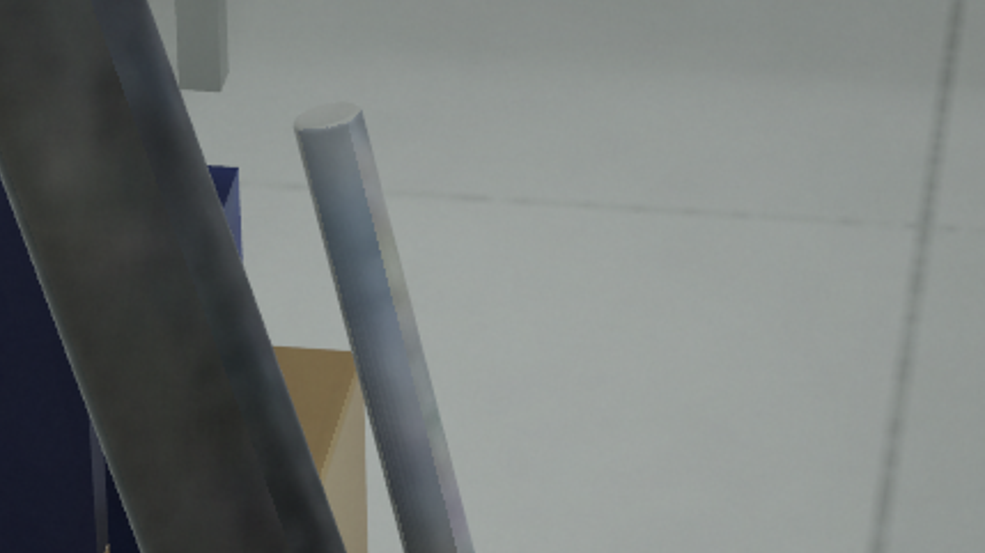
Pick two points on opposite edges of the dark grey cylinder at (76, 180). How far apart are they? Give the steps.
Actual size ≈ 6.0 cm
Endpoints: (11, 204), (197, 136)
Size in pixels = √((197 − 11)² + (204 − 136)²) = 198 px
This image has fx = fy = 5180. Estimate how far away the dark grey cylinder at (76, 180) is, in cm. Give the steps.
Distance = focal length × actual size / size in pixels = 5180 × 6.0 / 198 = 157.0 cm
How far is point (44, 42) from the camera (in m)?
1.542
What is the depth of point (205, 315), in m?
1.572
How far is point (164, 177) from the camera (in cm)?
156.2
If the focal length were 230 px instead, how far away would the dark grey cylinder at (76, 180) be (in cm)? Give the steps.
Distance = focal length × actual size / size in pixels = 230 × 6.0 / 198 = 7.0 cm
